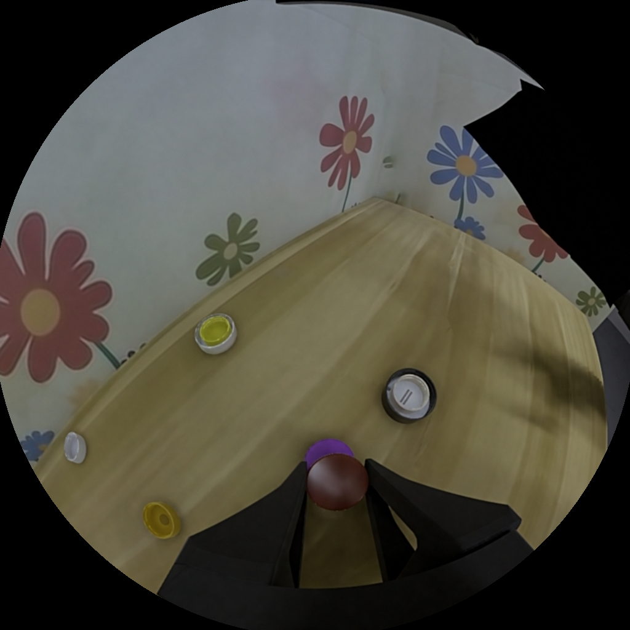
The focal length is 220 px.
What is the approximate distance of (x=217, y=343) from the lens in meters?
0.182

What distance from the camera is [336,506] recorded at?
72 millimetres

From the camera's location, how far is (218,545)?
0.91 inches

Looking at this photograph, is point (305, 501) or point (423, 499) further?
point (305, 501)

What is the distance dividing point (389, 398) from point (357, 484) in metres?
0.089

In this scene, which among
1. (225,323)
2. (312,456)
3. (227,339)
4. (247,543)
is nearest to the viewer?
(247,543)

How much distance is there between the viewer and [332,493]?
0.250 feet

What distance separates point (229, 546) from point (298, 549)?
0.053 metres

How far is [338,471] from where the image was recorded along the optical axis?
8.3cm

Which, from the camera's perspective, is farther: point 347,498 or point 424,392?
point 424,392

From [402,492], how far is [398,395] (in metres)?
0.116

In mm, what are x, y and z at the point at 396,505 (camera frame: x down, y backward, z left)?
(60, -49, -26)

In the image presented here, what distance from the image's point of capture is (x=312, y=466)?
8.5 centimetres

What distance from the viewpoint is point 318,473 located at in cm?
8.3

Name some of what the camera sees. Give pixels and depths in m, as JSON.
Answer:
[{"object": "golden yellow bottle cap", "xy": [160, 510], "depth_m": 0.088}, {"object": "dark red bottle cap", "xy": [325, 483], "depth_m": 0.079}]

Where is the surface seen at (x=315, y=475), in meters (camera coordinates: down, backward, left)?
(0.073, -0.082, 0.000)

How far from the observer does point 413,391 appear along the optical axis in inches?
6.28

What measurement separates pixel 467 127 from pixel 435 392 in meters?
0.178
